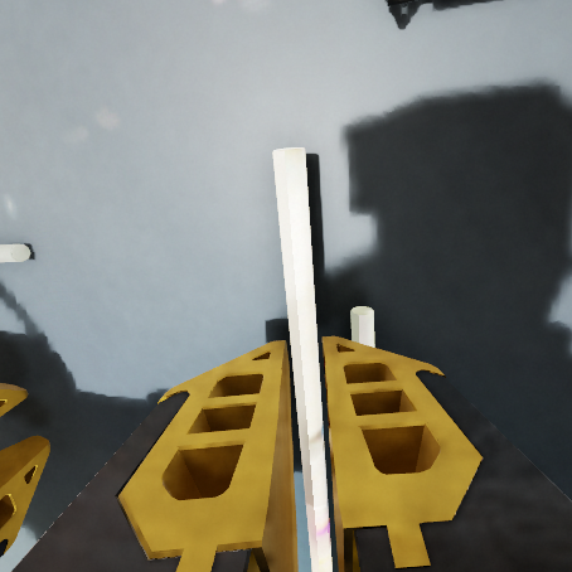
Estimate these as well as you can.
Is the surface at column 247, row 439 nearer to the camera than the long wooden stick at column 297, row 209, or the other way round?
The surface at column 247, row 439.

Work out how far the surface at column 309, row 290 is from the camera's viewpoint. Roughly is fine.
0.09 m.

Who's farther from the camera here, the surface at column 360, row 405 or the surface at column 208, row 536?
The surface at column 360, row 405.

